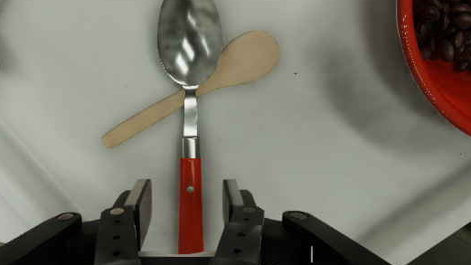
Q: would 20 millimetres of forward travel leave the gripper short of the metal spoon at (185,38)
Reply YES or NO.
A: YES
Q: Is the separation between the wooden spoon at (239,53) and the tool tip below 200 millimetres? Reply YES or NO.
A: YES
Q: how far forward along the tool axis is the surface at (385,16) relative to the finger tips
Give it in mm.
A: 50 millimetres
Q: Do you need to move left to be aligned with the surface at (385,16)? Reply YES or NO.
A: NO
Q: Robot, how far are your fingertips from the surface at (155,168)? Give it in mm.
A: 56 millimetres
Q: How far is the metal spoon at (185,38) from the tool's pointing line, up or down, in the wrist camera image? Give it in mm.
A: up 84 millimetres
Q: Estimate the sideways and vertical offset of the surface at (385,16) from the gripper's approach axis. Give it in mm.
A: right 122 millimetres, up 97 millimetres
